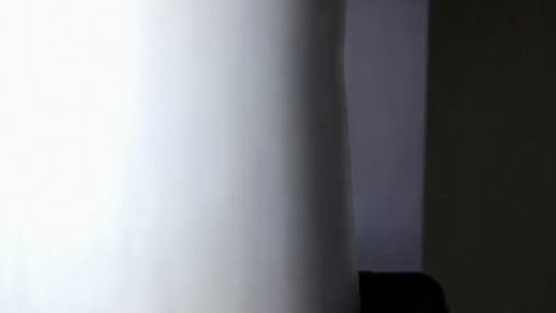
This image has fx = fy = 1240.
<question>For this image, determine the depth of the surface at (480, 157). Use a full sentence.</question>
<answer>Looking through the camera, the surface at (480, 157) is about 39.4 cm away.</answer>
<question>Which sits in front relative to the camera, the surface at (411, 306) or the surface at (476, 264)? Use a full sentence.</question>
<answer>Measured from the camera, the closer of the surface at (411, 306) and the surface at (476, 264) is the surface at (411, 306).</answer>
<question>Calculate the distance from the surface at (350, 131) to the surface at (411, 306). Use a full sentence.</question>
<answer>The actual distance between the surface at (350, 131) and the surface at (411, 306) is close to 5.7 cm.</answer>
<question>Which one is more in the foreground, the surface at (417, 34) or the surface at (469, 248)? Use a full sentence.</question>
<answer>Of the two, the surface at (417, 34) and the surface at (469, 248), the one nearest the camera is the surface at (417, 34).</answer>
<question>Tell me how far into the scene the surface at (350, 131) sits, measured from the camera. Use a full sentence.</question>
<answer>From where the picture was taken, the surface at (350, 131) is about 14.1 cm away.</answer>
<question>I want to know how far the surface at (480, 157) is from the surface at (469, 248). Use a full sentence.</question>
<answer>A straight line from the surface at (480, 157) to the surface at (469, 248) would be 2.9 cm long.</answer>
